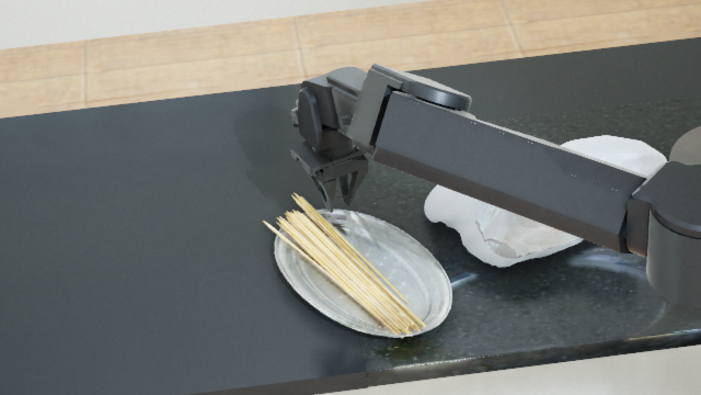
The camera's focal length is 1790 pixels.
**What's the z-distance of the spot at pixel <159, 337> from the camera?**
It's about 8 ft away.

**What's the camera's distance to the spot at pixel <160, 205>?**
Approximately 9 ft.

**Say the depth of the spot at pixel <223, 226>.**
I'd say 9 ft.

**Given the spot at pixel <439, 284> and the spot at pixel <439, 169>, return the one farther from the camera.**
My answer is the spot at pixel <439, 284>.

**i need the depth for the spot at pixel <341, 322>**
About 8 ft from the camera.

